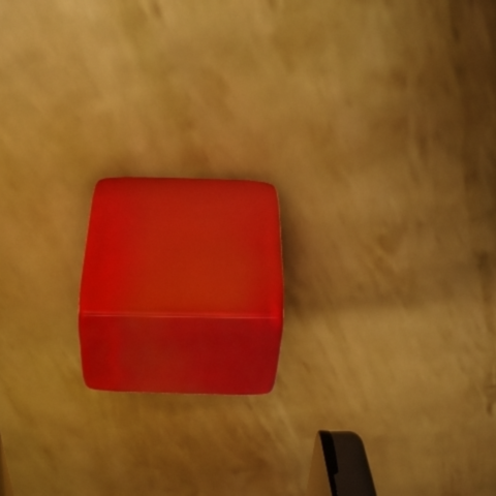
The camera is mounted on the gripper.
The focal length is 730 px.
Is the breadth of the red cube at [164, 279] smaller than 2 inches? Yes.
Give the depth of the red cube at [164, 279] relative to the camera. ~5.6 inches.
